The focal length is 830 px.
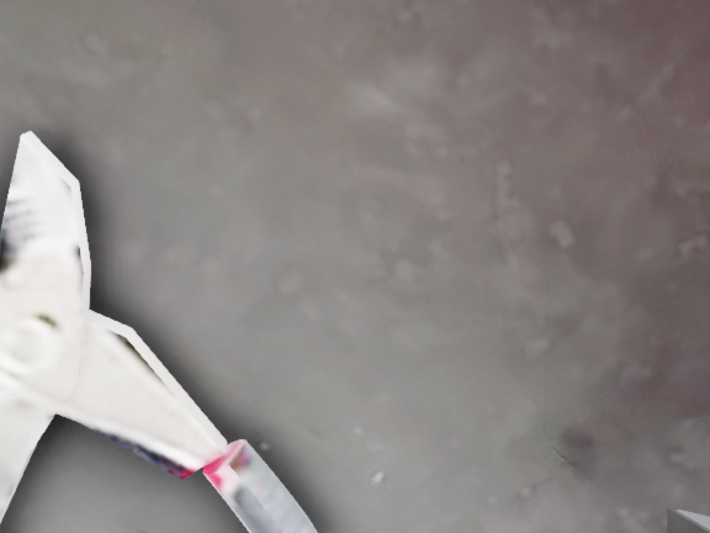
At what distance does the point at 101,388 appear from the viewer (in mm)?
177

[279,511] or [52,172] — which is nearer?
[52,172]

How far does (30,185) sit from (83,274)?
0.066 ft

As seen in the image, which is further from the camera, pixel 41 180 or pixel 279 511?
pixel 279 511

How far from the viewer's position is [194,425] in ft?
0.59

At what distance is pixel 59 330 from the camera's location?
172 mm

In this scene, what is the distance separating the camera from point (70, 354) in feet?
0.57

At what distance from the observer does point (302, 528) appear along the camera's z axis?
18.8cm

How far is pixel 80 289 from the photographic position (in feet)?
0.56

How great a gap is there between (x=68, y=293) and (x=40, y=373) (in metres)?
0.02

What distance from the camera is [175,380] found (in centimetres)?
18.4

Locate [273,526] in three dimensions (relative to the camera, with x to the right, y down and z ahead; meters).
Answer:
(-0.018, 0.058, 0.185)

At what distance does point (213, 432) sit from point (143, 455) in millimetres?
16

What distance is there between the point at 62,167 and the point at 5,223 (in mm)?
16

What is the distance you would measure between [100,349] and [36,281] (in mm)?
19

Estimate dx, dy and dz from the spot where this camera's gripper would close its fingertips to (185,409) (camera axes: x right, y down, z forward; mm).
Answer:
(-42, -13, 62)

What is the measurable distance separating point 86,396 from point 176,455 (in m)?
0.02

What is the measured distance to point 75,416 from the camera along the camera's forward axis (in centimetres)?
17.8

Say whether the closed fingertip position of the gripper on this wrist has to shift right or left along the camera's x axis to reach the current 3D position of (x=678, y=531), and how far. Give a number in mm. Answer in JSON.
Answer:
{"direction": "right", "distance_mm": 40}

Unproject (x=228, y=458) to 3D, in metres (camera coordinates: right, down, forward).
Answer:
(-0.028, 0.042, 0.183)

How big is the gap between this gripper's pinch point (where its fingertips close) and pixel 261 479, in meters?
0.07

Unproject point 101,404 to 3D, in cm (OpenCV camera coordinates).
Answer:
(-5.4, 2.9, 17.8)

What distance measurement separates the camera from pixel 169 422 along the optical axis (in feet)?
0.59
